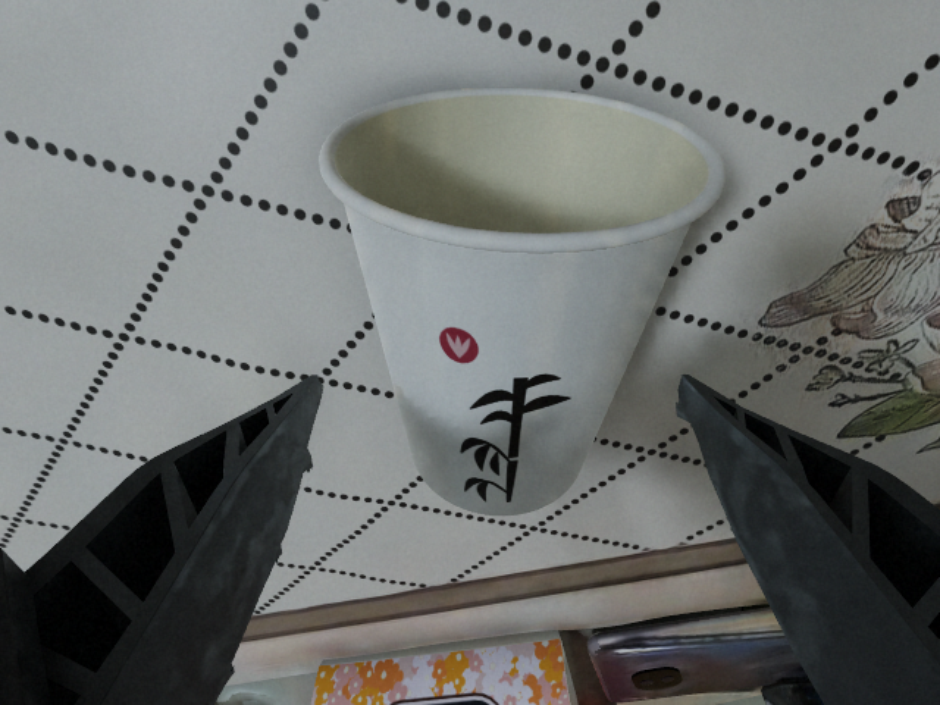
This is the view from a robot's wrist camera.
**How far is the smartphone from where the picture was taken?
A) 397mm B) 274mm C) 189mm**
B) 274mm

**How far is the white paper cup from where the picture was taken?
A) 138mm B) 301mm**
A) 138mm

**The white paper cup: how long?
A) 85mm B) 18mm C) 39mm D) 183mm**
A) 85mm

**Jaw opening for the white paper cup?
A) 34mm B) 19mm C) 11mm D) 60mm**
D) 60mm

